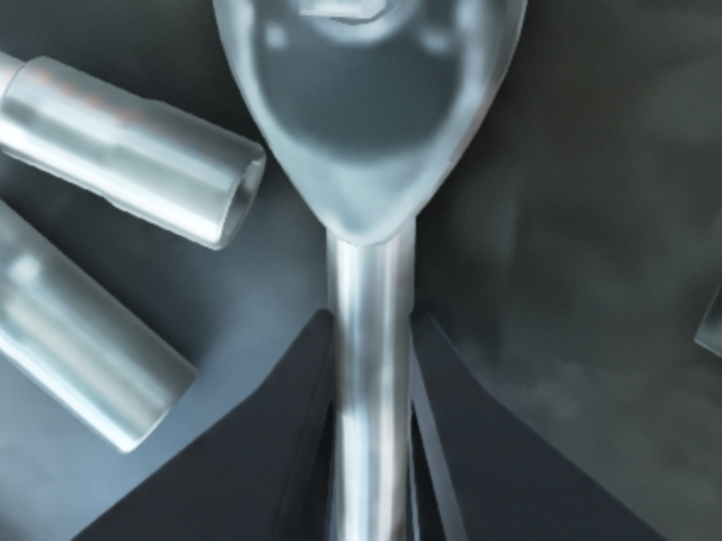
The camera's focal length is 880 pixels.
Of the spot at column 514, row 514 and the deep silver socket @ column 22, row 316, which has the smaller depth?
The spot at column 514, row 514

How far does the spot at column 455, row 97 lie from the point of view of this shot?
11.4 cm

What's the camera's distance to the spot at column 168, row 387?
15.1 cm

